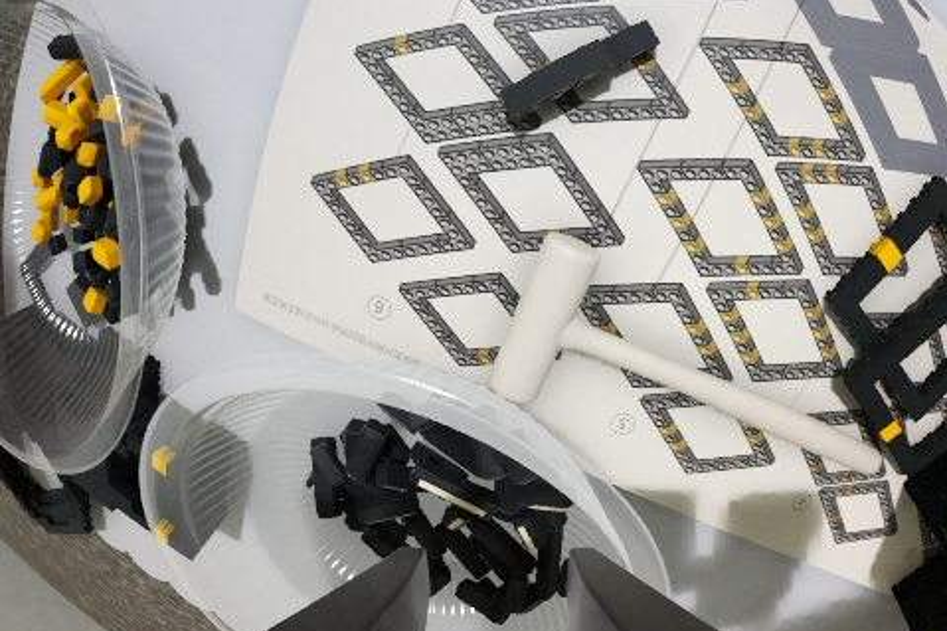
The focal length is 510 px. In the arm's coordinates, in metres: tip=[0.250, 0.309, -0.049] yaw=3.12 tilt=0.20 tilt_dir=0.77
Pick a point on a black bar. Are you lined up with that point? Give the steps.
Black bar: pixel (578, 62)
Where the gripper would land: (525, 431)
Offset right in the picture ≈ 0.008 m
Offset up in the picture ≈ 0.085 m
Picture right, in the arm's axes = (cos(yaw), sin(yaw)) = (cos(3.12), sin(3.12)) = (-1.000, 0.022)
Picture up, in the arm's axes = (-sin(yaw), cos(yaw)) = (-0.022, -1.000)
Move = offset right · picture right + offset up · picture up = 0.008 · (-1.000, 0.022) + 0.085 · (-0.022, -1.000) = (-0.010, -0.085) m
Goal = tip + move = (0.250, 0.309) + (-0.010, -0.085) = (0.240, 0.224) m
Length of the move = √((-0.010)² + (-0.085)²) = 0.086 m
Lined up (within 0.02 m)? 0.086 ≥ 0.02, so no
